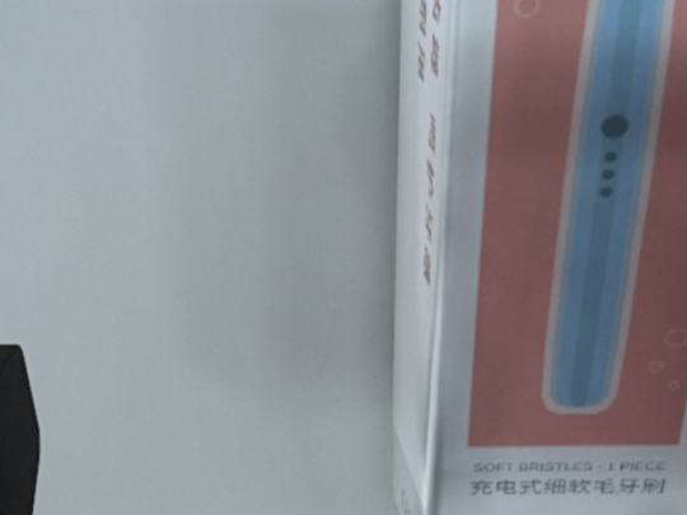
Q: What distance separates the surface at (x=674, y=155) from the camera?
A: 6.9 in.
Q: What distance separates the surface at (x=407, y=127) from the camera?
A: 7.7 in.
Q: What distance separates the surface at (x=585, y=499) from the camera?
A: 8.5 in.
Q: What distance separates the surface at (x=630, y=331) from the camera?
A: 7.6 in.
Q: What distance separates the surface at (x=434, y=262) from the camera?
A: 7.5 in.
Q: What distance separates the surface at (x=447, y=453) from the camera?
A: 8.2 in.
